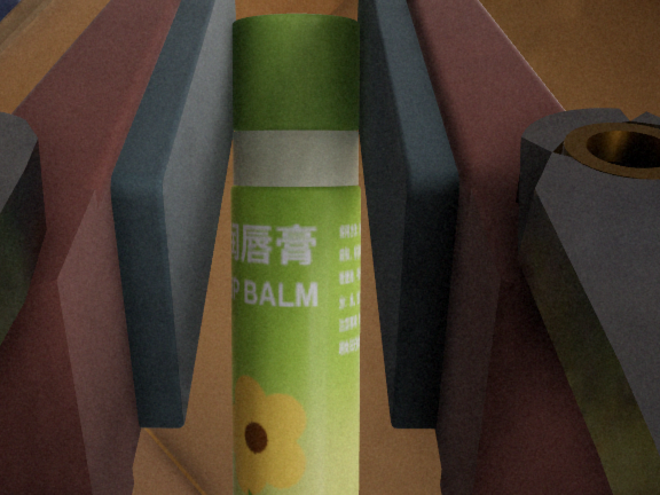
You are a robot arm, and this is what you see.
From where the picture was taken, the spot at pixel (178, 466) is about 10 in away.
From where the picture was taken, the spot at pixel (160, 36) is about 3 in away.
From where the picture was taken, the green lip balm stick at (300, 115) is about 4 in away.
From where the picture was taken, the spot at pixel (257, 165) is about 4 in away.
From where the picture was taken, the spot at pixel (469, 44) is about 3 in away.
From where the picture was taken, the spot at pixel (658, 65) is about 10 in away.
